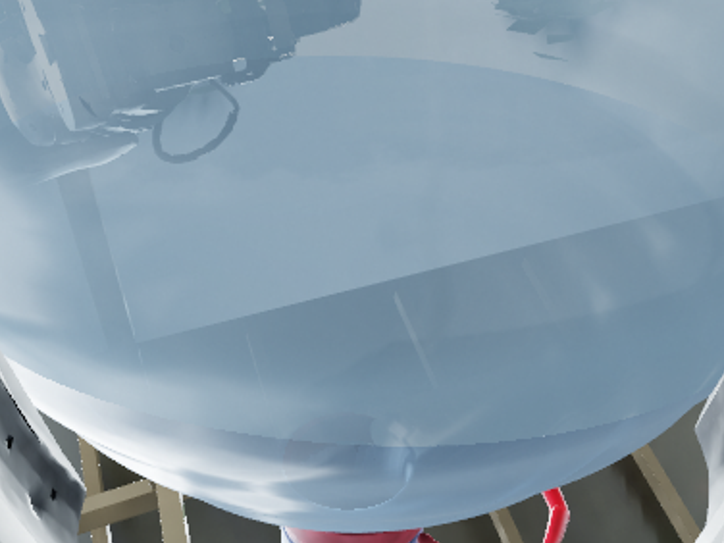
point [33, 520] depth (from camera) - 10.4 centimetres
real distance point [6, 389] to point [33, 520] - 2.2 centimetres
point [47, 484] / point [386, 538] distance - 15.7 centimetres
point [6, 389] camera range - 10.3 centimetres
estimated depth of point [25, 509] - 10.2 centimetres
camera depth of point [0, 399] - 10.1 centimetres
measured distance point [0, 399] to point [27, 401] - 1.4 centimetres
